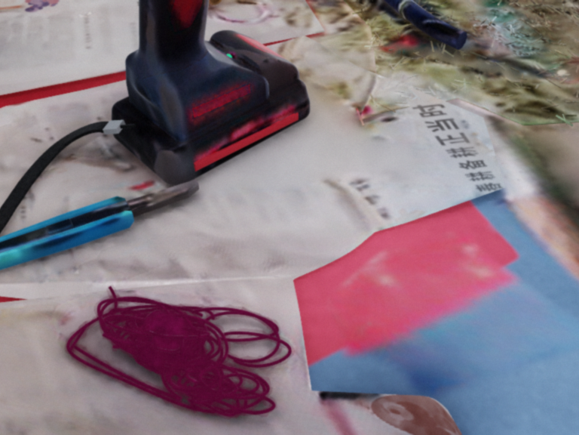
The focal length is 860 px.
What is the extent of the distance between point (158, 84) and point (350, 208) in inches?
5.49

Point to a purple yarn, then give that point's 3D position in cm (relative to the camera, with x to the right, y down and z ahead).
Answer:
(165, 344), at (-6.4, 6.5, 44.1)

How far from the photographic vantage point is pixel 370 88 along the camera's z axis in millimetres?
617

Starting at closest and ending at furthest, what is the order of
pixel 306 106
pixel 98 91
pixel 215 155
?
pixel 215 155 → pixel 306 106 → pixel 98 91

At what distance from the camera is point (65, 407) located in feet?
1.417

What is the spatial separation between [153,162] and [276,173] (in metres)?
0.079

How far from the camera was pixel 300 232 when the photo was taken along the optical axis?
517 mm

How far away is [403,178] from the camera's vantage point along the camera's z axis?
54.8cm

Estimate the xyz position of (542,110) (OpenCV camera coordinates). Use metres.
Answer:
(0.173, -0.073, 0.593)

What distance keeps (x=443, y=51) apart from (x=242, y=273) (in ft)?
0.824

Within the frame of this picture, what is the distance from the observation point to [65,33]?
0.688m

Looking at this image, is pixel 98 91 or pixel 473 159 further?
pixel 98 91

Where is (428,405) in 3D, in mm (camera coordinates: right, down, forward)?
(69, 93, 427)

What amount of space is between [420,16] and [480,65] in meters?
0.062

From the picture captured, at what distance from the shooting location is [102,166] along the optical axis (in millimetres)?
569

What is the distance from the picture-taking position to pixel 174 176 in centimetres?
54.3

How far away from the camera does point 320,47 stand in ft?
2.161

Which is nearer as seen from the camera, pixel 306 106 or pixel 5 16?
pixel 306 106
